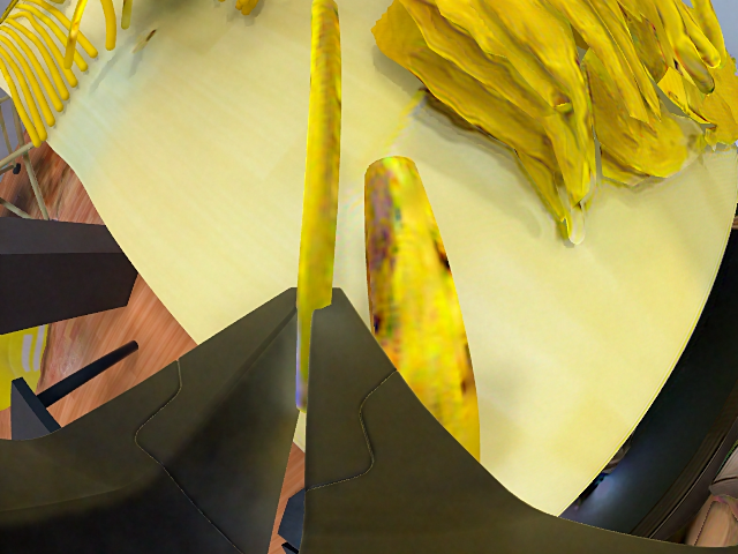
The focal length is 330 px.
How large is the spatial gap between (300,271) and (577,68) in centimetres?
12.3

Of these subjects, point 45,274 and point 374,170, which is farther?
point 45,274

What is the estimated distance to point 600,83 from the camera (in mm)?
116

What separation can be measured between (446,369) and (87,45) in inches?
11.64

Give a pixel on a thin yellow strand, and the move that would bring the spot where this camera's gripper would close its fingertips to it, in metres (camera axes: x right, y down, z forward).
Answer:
(61,88), offset (-0.208, -0.142, 0.063)

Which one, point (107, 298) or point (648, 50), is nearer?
point (648, 50)

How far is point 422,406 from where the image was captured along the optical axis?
1.24 inches

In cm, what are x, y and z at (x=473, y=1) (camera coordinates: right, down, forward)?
(4.0, -10.5, 9.2)

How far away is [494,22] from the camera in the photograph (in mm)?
92

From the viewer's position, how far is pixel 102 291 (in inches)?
20.49

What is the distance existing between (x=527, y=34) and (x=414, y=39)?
0.056 meters

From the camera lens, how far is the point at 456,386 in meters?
0.081

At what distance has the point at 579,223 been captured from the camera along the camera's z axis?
13.3 cm

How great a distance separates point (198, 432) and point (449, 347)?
2.54 inches

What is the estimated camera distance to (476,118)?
0.128 meters

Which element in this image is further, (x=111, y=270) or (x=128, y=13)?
(x=111, y=270)

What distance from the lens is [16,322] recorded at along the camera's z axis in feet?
1.020

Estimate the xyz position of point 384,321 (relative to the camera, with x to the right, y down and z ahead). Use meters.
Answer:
(0.004, 0.011, 0.082)
